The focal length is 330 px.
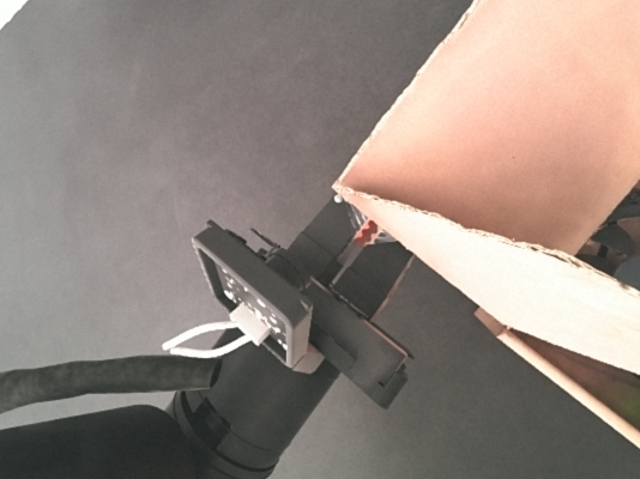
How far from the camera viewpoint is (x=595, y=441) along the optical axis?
229 mm

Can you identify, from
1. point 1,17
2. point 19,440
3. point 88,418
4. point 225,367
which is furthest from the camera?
point 1,17

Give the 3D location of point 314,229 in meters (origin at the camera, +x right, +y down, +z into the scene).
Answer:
(-0.003, -0.006, 0.166)

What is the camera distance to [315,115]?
1.007 feet

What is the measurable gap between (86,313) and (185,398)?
0.29m

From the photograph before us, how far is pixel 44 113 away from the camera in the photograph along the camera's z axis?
41.4cm

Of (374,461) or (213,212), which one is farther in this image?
(213,212)

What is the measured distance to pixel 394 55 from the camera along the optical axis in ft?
0.95

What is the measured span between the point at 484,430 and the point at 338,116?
0.914 feet

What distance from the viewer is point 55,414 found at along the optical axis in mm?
365

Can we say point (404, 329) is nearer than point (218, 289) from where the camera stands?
No

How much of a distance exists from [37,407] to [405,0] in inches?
22.14

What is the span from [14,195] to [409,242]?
508 mm

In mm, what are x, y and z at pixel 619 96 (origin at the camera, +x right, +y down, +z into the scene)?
(134, -64, 143)

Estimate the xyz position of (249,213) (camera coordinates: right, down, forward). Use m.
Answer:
(-0.067, -0.026, 0.318)

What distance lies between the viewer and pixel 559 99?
13.7 centimetres

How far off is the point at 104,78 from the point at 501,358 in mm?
504

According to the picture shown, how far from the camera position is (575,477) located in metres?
0.23

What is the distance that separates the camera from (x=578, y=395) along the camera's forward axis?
0.16 meters

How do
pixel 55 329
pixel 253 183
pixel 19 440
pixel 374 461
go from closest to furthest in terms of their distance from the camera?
pixel 19 440, pixel 374 461, pixel 253 183, pixel 55 329

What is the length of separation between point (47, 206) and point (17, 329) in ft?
0.48

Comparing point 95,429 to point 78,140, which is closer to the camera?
point 95,429

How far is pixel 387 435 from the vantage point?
0.27 metres
